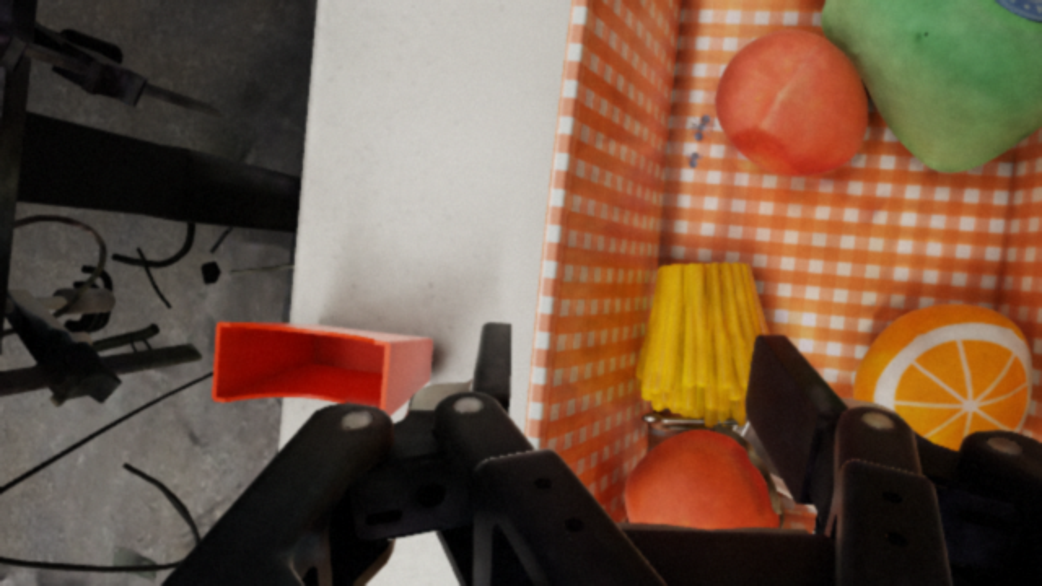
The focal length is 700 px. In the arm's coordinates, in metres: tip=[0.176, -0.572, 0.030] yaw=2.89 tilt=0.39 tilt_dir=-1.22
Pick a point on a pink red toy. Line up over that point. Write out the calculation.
Pink red toy: pixel (803, 124)
Going straight down, the gripper lands at: (645, 322)
Error right in the picture ≈ 0.050 m
Error up in the picture ≈ 0.072 m
Picture right, in the arm's axes = (cos(yaw), sin(yaw)) = (cos(2.89), sin(2.89)) = (-0.969, 0.249)
Picture up, in the arm's axes = (-sin(yaw), cos(yaw)) = (-0.249, -0.969)
Move = error right × picture right + error up × picture up = 0.050 × (-0.969, 0.249) + 0.072 × (-0.249, -0.969) = (-0.066, -0.057) m
Goal = tip + move = (0.176, -0.572) + (-0.066, -0.057) = (0.110, -0.629) m
Length of the move = √((-0.066)² + (-0.057)²) = 0.087 m
Lined up to begin with (within 0.02 m)? 0.087 ≥ 0.02, so no
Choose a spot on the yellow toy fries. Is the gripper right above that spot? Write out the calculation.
Yellow toy fries: pixel (717, 316)
Going straight down, the gripper lands at: (645, 322)
Error right in the picture ≈ 0.027 m
Error up in the picture ≈ 0.005 m
Picture right, in the arm's axes = (cos(yaw), sin(yaw)) = (cos(2.89), sin(2.89)) = (-0.969, 0.249)
Picture up, in the arm's axes = (-sin(yaw), cos(yaw)) = (-0.249, -0.969)
Move = error right × picture right + error up × picture up = 0.027 × (-0.969, 0.249) + 0.005 × (-0.249, -0.969) = (-0.027, 0.002) m
Goal = tip + move = (0.176, -0.572) + (-0.027, 0.002) = (0.149, -0.570) m
Length of the move = √((-0.027)² + 0.002²) = 0.027 m
Lined up (within 0.02 m)? 0.027 ≥ 0.02, so no
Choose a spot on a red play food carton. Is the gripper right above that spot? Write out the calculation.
Red play food carton: pixel (373, 357)
Going straight down, the gripper lands at: (645, 322)
Error right in the picture ≈ -0.124 m
Error up in the picture ≈ -0.026 m
Picture right, in the arm's axes = (cos(yaw), sin(yaw)) = (cos(2.89), sin(2.89)) = (-0.969, 0.249)
Picture up, in the arm's axes = (-sin(yaw), cos(yaw)) = (-0.249, -0.969)
Move = error right × picture right + error up × picture up = -0.124 × (-0.969, 0.249) + (-0.026) × (-0.249, -0.969) = (0.127, -0.006) m
Goal = tip + move = (0.176, -0.572) + (0.127, -0.006) = (0.303, -0.578) m
Length of the move = √(0.127² + (-0.006)²) = 0.127 m
Lined up (within 0.02 m)? 0.127 ≥ 0.02, so no
